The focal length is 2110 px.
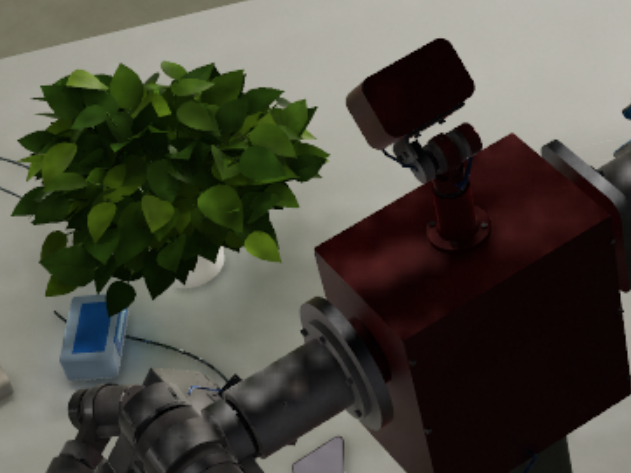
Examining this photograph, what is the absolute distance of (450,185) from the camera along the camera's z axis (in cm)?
214.7

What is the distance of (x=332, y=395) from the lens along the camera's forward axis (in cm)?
218.9

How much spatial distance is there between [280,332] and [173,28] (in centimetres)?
76.9

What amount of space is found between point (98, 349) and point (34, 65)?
0.760m

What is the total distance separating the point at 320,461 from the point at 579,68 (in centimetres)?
85.9

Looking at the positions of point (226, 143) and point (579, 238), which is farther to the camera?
point (226, 143)

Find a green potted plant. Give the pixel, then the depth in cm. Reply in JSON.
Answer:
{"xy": [203, 196], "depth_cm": 293.5}

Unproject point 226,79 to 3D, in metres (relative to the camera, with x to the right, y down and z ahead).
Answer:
(-0.130, -0.229, 3.081)

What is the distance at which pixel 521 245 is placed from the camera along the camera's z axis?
218.5 centimetres

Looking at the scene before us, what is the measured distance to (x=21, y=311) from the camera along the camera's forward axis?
10.589 ft

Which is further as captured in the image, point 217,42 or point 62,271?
point 217,42

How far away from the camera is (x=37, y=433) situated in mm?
3045

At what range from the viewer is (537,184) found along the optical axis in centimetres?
224.4

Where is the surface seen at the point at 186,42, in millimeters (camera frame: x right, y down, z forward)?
(-221, -332, 3615)

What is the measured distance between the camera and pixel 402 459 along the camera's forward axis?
2.355 metres

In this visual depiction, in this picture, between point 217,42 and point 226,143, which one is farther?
point 217,42

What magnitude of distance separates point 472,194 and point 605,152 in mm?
1025

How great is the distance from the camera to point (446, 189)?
7.056 feet
